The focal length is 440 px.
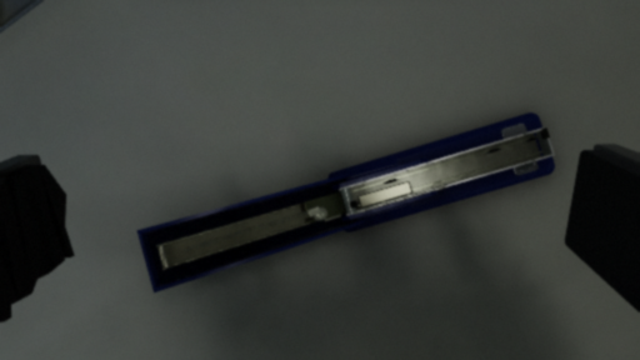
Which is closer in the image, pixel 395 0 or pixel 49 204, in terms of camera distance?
pixel 49 204

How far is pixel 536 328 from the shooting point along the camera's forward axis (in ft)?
0.81

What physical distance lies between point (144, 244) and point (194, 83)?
0.10 meters

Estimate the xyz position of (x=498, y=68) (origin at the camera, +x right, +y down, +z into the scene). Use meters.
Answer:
(0.102, -0.064, 0.252)

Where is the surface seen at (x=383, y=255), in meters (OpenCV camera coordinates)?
(0.036, 0.044, 0.255)

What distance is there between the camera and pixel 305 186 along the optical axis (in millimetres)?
224

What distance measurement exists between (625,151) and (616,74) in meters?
0.21

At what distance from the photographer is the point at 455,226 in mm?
252

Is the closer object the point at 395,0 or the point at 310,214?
the point at 310,214

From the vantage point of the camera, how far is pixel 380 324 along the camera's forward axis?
0.25 m

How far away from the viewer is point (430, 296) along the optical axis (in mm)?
252

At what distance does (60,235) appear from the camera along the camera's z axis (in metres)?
0.08

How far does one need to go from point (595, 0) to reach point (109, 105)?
0.29 metres

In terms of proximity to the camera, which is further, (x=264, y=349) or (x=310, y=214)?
(x=264, y=349)

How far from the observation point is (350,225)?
228 millimetres

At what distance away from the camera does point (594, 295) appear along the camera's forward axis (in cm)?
24.5

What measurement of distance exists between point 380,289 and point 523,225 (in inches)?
3.47
